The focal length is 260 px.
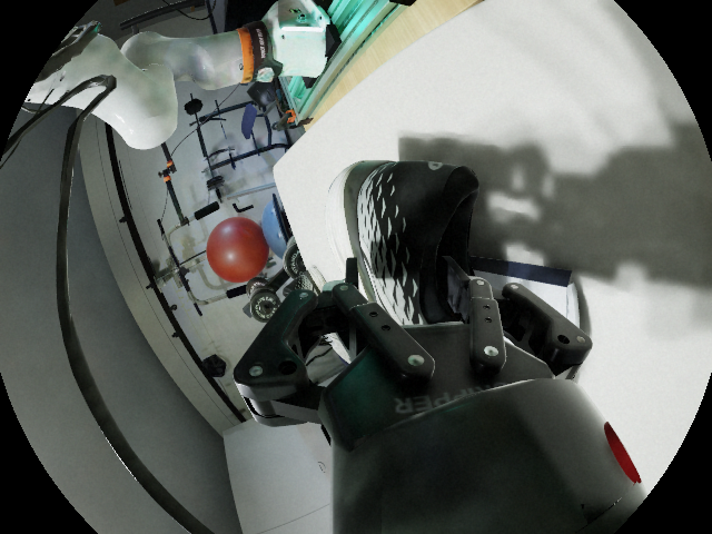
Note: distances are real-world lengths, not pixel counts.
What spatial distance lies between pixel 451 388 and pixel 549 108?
0.495 ft

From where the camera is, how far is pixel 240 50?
0.28 m

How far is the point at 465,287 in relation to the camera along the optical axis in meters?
0.13

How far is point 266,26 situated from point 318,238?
1.482ft

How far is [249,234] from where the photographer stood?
6.219 feet

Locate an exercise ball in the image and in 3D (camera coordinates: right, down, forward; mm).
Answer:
(239, 246), at (-895, -158, 1826)

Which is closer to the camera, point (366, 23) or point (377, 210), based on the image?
point (377, 210)

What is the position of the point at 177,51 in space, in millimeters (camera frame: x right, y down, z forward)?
(-292, -352, 237)

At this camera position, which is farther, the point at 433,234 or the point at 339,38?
the point at 339,38

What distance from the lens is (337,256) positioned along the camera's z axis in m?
0.20

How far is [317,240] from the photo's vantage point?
0.56 metres

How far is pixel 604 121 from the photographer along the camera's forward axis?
7.0 cm

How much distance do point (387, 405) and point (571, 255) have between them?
14.6 cm

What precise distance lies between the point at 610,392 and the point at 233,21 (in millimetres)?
871

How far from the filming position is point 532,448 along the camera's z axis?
0.03m

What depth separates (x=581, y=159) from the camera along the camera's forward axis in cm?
9.2

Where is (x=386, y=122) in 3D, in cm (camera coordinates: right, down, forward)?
(2.9, -13.8, 21.7)

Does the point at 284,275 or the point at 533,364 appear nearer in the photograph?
the point at 533,364
